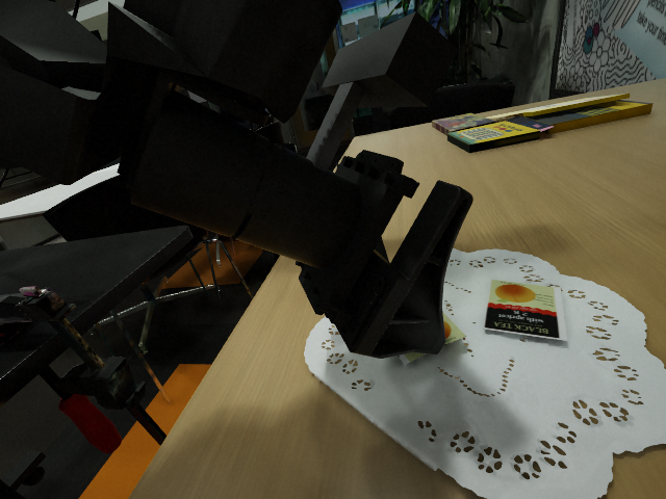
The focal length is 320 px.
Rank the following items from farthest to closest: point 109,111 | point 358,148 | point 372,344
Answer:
point 358,148 > point 372,344 > point 109,111

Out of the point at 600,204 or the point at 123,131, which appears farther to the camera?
the point at 600,204

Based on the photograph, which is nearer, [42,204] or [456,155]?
[456,155]

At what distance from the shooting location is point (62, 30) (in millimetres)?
136

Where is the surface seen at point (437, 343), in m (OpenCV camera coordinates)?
(0.071, 0.064, 0.216)

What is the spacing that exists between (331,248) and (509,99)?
1.352 meters

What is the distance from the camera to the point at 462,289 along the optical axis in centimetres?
29.3

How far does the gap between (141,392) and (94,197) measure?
932 mm

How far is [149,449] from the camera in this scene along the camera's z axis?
1.056 metres

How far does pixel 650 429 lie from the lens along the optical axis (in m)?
0.164

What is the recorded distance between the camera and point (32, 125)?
0.368 feet

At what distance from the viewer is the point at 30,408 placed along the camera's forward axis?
1348 mm

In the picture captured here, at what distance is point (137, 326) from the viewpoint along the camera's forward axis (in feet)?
5.658

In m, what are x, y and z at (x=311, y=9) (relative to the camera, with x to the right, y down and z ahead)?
(-0.008, -0.089, 0.118)

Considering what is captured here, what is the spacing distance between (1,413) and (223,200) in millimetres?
1965

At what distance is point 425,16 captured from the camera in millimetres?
1660

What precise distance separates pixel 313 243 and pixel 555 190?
0.414 meters

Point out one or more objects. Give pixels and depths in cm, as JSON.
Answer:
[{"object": "yellow box", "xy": [468, 139], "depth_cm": 68.6}, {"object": "yellow carton", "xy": [586, 103], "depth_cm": 67.6}, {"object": "white doily", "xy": [549, 398], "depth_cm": 19.0}, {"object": "tea packet", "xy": [527, 299], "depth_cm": 25.7}]
